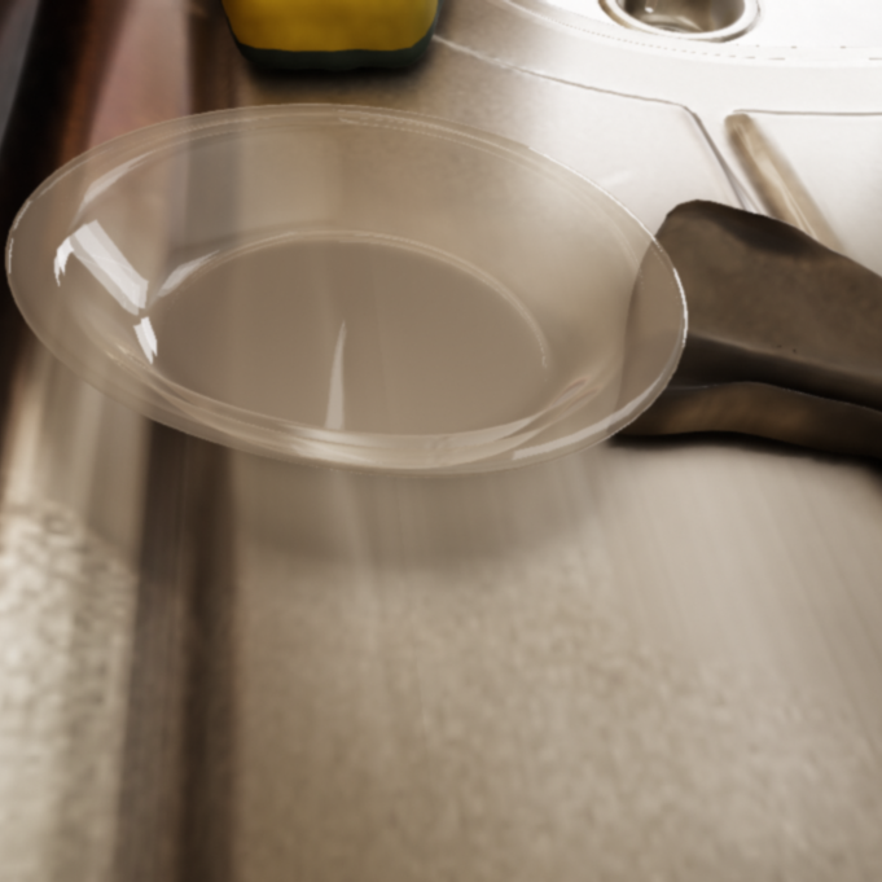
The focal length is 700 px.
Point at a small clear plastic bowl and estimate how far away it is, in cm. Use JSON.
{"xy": [211, 250], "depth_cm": 15.6}
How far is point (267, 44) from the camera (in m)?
0.189
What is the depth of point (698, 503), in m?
0.130
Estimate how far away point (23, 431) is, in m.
0.121
